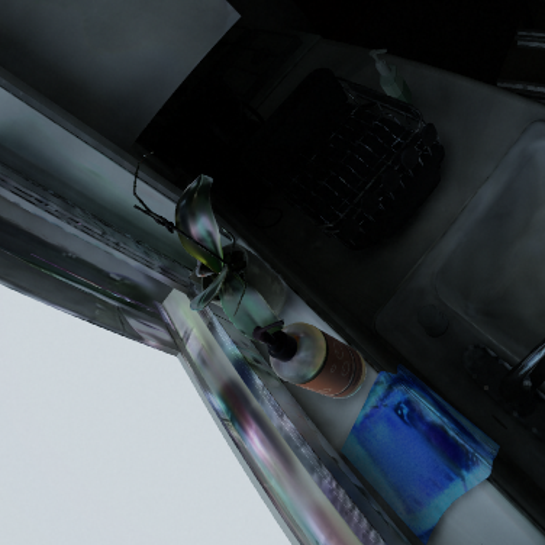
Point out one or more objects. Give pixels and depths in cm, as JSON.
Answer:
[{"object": "dish rack", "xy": [352, 150], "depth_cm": 104.7}, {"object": "potted plant", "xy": [255, 296], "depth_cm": 55.8}, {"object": "soap bottle", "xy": [315, 348], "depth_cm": 45.8}, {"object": "flat blue rectangle", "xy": [441, 455], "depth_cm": 44.0}]

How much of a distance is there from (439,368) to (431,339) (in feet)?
0.193

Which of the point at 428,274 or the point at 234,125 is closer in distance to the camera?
the point at 428,274

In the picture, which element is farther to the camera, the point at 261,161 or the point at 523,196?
the point at 261,161

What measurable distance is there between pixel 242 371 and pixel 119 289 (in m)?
0.256

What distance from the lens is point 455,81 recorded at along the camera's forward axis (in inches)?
38.00

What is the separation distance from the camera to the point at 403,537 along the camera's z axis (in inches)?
16.61

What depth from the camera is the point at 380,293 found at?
878mm

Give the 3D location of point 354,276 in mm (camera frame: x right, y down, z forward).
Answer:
(169, 7, 932)

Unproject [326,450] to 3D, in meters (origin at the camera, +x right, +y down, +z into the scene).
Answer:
(0.063, 0.208, 0.506)

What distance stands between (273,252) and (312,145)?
0.301 meters

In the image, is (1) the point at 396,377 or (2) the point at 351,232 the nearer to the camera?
(1) the point at 396,377

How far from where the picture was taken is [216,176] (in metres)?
1.103

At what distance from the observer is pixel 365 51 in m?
1.210

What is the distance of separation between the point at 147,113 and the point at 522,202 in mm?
743

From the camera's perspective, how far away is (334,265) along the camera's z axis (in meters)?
0.975

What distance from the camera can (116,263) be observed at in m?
0.672

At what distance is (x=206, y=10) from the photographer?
2.190 feet
